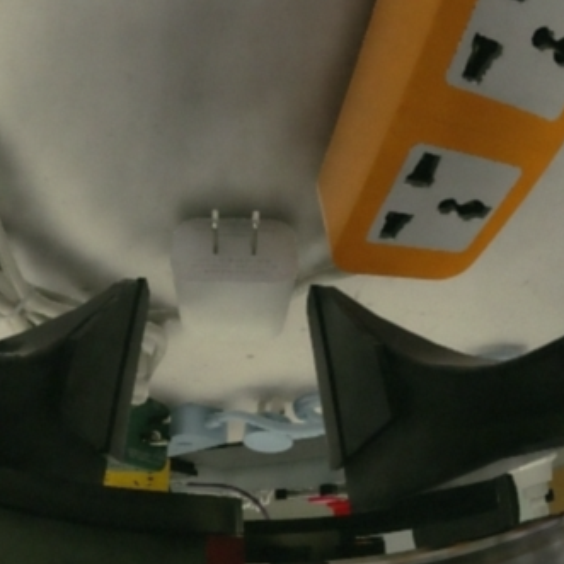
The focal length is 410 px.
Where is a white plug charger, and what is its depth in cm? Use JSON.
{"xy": [235, 299], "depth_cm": 13.9}
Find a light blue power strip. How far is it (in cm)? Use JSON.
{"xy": [198, 420], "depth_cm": 30.3}
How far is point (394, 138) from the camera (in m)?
0.083
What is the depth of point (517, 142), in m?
0.080
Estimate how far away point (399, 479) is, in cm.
7.7
